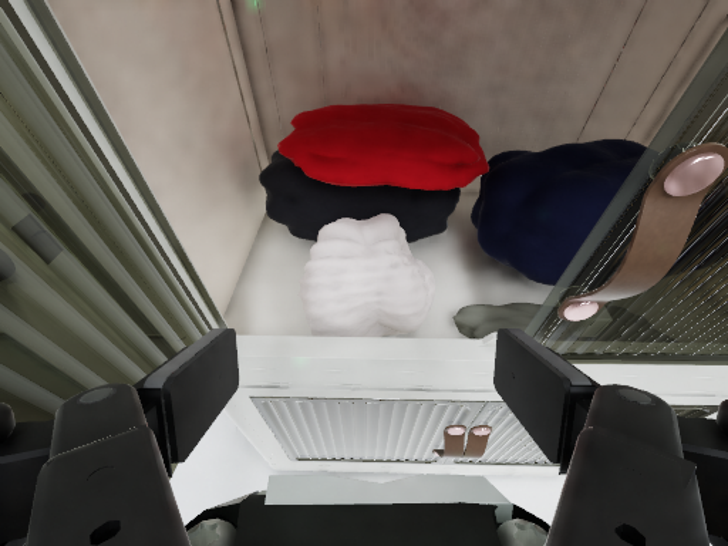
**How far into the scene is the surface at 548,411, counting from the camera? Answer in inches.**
3.0 inches

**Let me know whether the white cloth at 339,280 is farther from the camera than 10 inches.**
No

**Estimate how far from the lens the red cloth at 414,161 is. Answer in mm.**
246 millimetres

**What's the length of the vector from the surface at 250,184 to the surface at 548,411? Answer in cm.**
34.3 centimetres

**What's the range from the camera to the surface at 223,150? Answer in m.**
0.279 metres

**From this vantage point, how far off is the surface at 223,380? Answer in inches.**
3.7 inches

